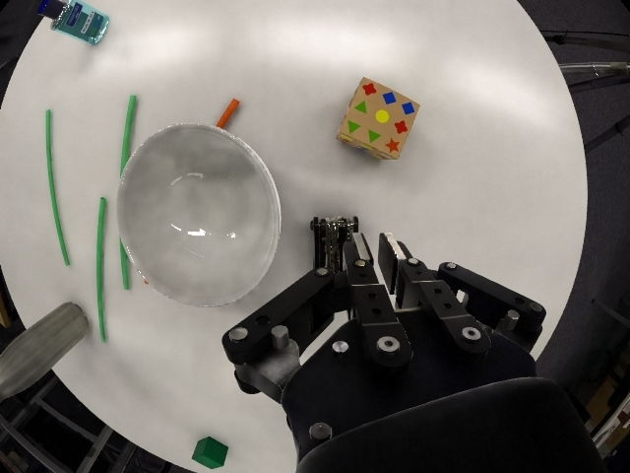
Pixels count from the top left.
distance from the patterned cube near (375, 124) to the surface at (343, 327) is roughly 6.7 in
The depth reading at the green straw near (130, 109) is 9.2 in.
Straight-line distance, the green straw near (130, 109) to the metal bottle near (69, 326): 13.3 in.
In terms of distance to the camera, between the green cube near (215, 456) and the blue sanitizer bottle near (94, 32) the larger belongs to the green cube.
